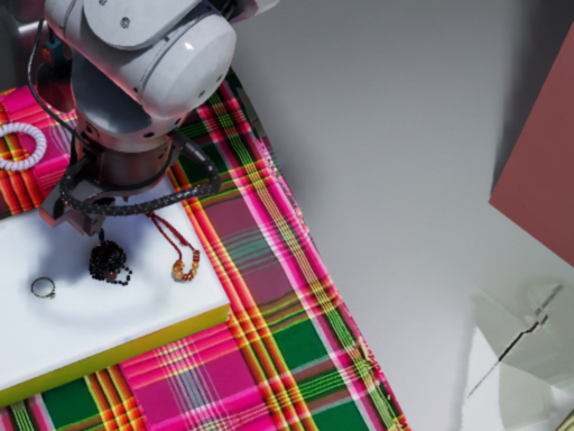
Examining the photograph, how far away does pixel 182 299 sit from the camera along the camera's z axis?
0.965 metres

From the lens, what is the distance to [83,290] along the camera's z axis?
960 millimetres

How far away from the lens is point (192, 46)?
0.657 meters

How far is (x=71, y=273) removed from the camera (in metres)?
0.967

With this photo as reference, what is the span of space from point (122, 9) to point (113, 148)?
0.138m

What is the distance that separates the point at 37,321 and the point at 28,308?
0.015m

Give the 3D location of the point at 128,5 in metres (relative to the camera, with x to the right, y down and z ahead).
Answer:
(-0.090, -0.119, 0.641)

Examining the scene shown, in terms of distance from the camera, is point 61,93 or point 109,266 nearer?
point 61,93

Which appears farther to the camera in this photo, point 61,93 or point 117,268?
point 117,268

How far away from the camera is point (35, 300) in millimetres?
950

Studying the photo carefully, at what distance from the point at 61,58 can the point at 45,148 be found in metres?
0.272

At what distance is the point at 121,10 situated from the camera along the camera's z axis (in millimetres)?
643

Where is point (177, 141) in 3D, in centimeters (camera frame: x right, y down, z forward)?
(-7.3, -4.9, 75.8)

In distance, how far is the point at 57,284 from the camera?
3.150ft

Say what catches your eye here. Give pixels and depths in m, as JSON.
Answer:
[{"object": "red cord bracelet", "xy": [179, 263], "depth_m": 0.970}, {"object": "spiral hair tie", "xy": [33, 158], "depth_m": 1.052}, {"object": "dark beaded accessory", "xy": [108, 251], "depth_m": 0.961}]

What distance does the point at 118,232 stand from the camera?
99.3 centimetres

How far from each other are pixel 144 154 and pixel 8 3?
17.11 inches

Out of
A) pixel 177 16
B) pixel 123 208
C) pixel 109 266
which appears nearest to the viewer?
pixel 177 16
